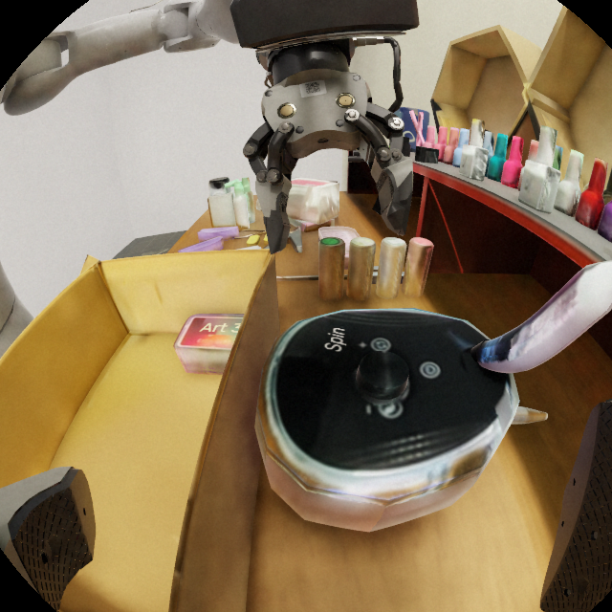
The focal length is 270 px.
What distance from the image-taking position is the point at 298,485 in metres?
0.10

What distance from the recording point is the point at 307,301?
1.172ft

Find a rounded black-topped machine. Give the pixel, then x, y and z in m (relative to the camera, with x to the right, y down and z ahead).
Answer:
[416, 421], at (0.052, 0.054, 0.113)

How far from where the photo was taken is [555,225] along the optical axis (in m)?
0.13

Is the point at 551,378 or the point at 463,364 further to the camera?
the point at 551,378

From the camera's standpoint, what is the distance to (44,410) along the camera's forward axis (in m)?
0.16

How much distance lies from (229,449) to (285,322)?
0.21 meters

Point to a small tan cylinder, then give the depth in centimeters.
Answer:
(361, 280), 33.7 centimeters

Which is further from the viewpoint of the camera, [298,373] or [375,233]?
[375,233]

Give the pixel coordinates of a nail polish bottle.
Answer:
[590,201]

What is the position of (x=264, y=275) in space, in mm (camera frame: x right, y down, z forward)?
(-32, -23, 205)

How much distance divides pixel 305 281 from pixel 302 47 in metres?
0.31

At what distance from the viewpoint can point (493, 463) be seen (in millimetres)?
161

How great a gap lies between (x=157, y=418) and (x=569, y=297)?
302mm

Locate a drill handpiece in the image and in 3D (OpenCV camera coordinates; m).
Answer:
(551, 331), at (0.103, 0.009, 0.082)

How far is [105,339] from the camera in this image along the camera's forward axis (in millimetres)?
268

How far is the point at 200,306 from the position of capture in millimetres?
281

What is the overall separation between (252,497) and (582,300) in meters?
0.21

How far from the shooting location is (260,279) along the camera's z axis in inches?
7.83

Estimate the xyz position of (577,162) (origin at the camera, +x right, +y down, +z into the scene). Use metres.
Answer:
(0.275, -0.157, 0.152)

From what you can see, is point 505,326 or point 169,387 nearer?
point 169,387
